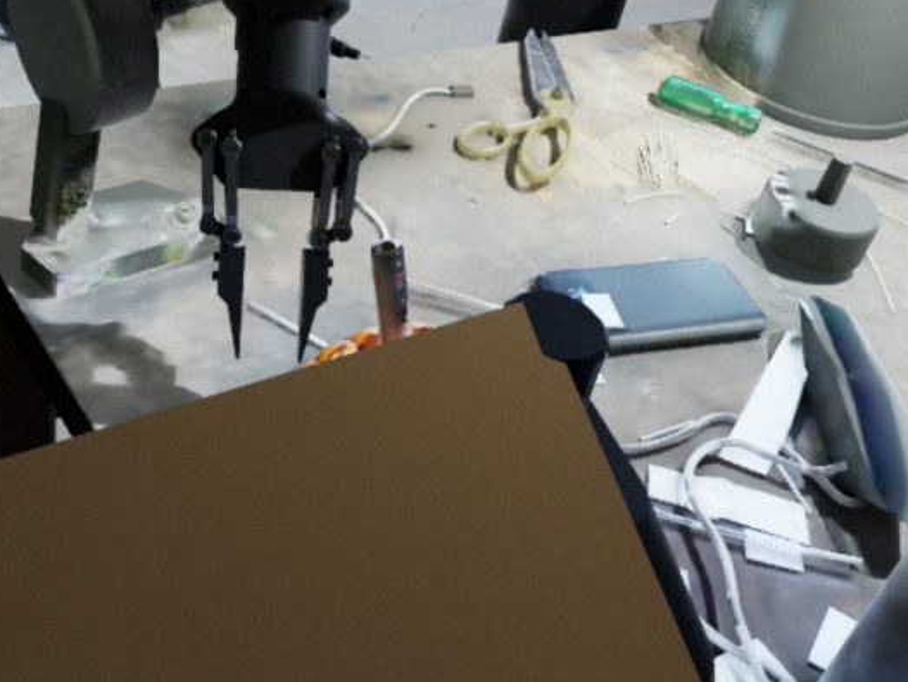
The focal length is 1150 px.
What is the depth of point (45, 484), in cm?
25.2
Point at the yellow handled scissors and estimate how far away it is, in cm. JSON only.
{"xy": [548, 63], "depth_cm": 99.6}
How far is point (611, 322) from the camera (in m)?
0.718
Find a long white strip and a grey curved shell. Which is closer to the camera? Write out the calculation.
Long white strip: at (760, 422), depth ≈ 67.5 cm
Grey curved shell: at (889, 475), depth ≈ 60.7 cm
Depths: 60.7 < 67.5
Closer: grey curved shell
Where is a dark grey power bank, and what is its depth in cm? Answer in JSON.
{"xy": [648, 287], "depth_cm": 75.4}
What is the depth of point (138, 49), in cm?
62.3
